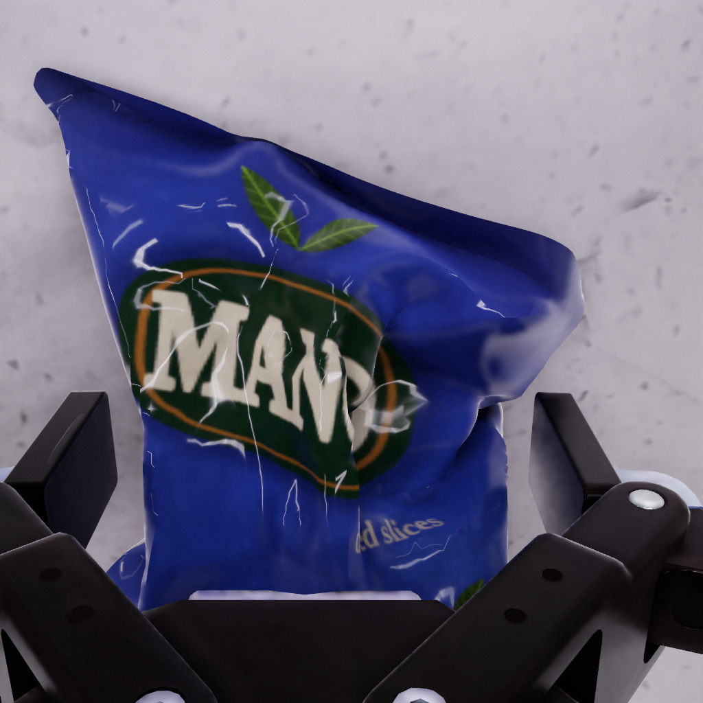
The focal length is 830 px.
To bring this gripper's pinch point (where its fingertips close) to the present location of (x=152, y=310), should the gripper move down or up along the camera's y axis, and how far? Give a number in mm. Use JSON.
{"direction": "up", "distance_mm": 19}

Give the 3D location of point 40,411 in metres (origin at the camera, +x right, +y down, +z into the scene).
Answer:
(-0.079, 0.015, 0.212)

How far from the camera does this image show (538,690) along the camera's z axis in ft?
0.286

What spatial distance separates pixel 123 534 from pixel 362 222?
0.126 metres

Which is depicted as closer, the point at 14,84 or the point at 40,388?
the point at 14,84

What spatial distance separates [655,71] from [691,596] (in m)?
0.115

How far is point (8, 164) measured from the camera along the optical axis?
18.9 centimetres

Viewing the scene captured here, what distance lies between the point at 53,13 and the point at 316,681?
15.0cm

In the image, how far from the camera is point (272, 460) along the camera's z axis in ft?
0.492

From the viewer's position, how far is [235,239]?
146 mm

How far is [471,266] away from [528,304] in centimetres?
1.3

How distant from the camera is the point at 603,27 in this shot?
0.583ft

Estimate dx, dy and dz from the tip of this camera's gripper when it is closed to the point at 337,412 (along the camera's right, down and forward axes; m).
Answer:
(0.004, -0.002, -0.043)

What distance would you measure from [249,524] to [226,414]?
21mm

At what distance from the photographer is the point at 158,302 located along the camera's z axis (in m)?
0.150

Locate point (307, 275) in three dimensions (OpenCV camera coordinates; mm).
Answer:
(-7, -13, 141)

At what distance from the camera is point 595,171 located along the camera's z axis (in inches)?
7.44

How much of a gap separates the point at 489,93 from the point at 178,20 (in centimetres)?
6.9

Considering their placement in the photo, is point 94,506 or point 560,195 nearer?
point 94,506

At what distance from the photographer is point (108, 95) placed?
16.4cm

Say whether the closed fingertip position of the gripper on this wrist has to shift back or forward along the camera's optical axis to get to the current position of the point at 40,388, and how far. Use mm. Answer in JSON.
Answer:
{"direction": "forward", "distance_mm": 30}

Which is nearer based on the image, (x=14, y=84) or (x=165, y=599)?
(x=165, y=599)

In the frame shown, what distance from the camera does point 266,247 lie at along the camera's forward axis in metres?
0.147

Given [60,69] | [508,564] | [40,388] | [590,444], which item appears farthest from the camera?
[40,388]

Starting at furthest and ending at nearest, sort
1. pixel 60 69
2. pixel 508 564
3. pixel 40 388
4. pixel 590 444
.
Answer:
pixel 40 388
pixel 60 69
pixel 590 444
pixel 508 564

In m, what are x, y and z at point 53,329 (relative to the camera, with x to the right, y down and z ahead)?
(-0.073, -0.005, 0.204)

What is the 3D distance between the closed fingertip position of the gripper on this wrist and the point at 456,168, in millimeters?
62
